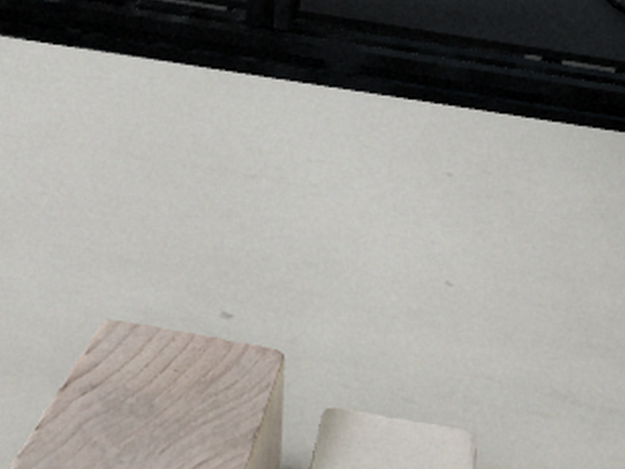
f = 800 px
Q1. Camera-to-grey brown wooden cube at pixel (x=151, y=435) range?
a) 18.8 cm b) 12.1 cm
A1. a) 18.8 cm

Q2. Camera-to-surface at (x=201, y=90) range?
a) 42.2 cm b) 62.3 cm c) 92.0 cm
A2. a) 42.2 cm

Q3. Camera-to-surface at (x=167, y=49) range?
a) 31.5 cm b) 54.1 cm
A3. b) 54.1 cm

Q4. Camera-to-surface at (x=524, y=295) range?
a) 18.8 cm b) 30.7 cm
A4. b) 30.7 cm

